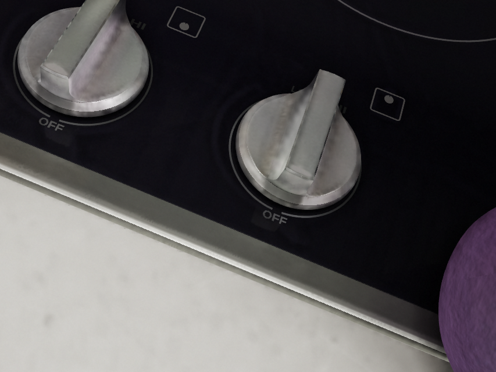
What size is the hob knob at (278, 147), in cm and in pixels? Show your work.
Actual size: about 4.1 cm
Opposite edges: (237, 156), (354, 131)
Size in pixels = sqrt((354 - 237)^2 + (156 - 131)^2) = 120 px
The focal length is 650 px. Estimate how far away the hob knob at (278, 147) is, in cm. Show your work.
Distance = focal length * actual size / size in pixels = 650 * 4.1 / 120 = 22.2 cm
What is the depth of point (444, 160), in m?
0.222
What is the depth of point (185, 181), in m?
0.201
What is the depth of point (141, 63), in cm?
20.9
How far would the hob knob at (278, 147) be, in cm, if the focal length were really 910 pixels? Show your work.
Distance = focal length * actual size / size in pixels = 910 * 4.1 / 120 = 31.1 cm
